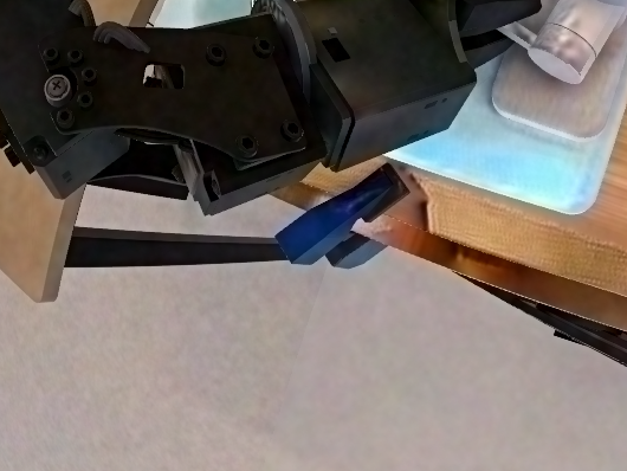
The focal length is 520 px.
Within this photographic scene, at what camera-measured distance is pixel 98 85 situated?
0.11 m

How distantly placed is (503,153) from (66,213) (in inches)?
16.12

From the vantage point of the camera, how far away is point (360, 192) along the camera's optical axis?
0.30m

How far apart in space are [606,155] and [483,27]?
82 mm

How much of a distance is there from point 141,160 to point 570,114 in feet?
0.54

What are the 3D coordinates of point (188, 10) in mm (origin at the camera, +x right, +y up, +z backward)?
(-78, 124, -280)

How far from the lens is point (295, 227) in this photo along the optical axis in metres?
0.29

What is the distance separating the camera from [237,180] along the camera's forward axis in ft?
0.42

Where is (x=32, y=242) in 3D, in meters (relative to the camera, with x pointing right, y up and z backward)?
(-0.283, -0.017, -0.479)

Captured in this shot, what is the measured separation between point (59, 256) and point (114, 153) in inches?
15.36

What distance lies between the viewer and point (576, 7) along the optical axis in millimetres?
161

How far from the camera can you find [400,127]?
0.15 meters

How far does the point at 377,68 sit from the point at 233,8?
20.0cm

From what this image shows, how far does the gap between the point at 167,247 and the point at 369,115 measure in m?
0.60

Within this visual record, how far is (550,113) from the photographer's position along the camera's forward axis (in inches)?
7.70

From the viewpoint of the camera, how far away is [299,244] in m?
0.29

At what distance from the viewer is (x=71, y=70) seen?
0.369ft

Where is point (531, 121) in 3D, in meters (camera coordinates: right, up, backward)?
(0.090, 0.047, -0.199)
